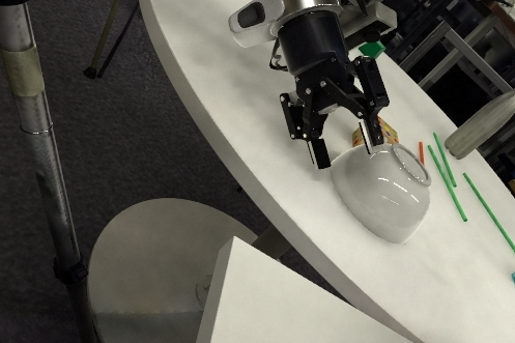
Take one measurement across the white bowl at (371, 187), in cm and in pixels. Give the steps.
True span ≈ 13.7 cm
Edge pixels: (348, 150), (421, 223)
Span in pixels = sqrt((421 - 348)^2 + (223 - 150)^2) = 103 px
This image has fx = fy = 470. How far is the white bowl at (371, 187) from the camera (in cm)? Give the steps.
Depth = focal length * true span / span in pixels = 470 * 13.7 / 103 = 62.5 cm
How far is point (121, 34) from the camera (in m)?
1.924
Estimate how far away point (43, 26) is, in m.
1.642
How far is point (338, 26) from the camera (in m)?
0.536
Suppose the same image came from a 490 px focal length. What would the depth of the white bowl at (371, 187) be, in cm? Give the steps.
Depth = focal length * true span / span in pixels = 490 * 13.7 / 103 = 65.2 cm
